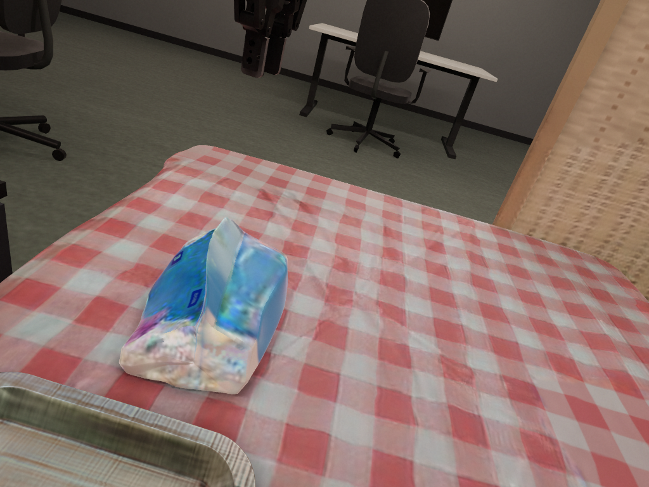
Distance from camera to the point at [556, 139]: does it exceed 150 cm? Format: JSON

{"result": false}

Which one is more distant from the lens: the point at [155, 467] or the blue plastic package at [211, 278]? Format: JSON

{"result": "blue plastic package at [211, 278]"}

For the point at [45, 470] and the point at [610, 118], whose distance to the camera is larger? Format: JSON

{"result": "point at [610, 118]"}

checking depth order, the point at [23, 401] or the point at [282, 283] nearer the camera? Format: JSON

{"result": "point at [23, 401]"}

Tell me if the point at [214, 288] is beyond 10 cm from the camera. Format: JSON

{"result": true}

